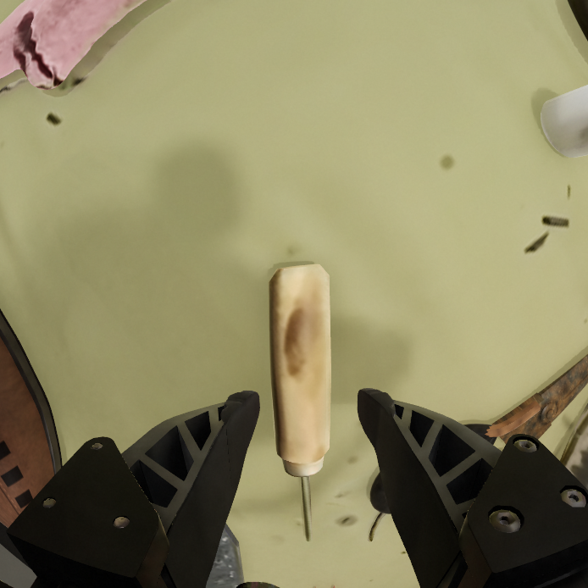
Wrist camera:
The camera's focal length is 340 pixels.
The lateral offset of the large scissors at (546, 409) from the gripper fingertips is 5.1 in right.
With respect to the fingers, the white glue bottle is located on the right.
To grasp the surface at (54, 431), the jaws have to slide left.
